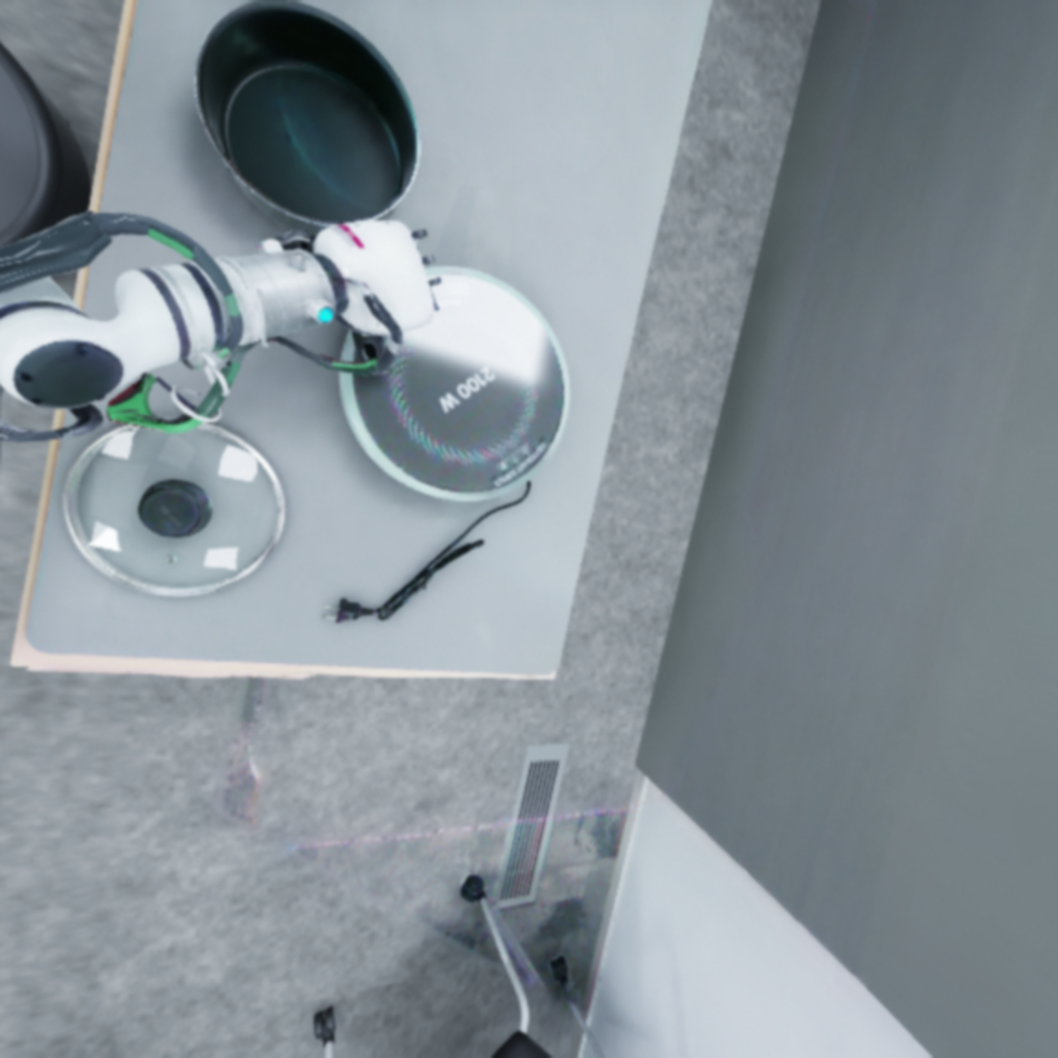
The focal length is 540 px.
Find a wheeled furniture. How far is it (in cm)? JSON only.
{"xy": [520, 1038], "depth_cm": 131.3}
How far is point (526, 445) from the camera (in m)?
0.688
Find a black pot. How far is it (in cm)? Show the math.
Pixel: (296, 160)
Edge pixels: (229, 168), (388, 62)
Apparent size = √((388 − 229)² + (168 − 62)²) = 191 px
Actual size ≈ 19.3 cm
Distance from the camera = focal length × actual size / apparent size = 540 × 19.3 / 191 = 54.6 cm
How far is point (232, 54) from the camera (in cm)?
52.2
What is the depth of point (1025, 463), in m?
1.016
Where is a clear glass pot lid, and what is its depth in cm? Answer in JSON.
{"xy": [122, 491], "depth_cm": 55.1}
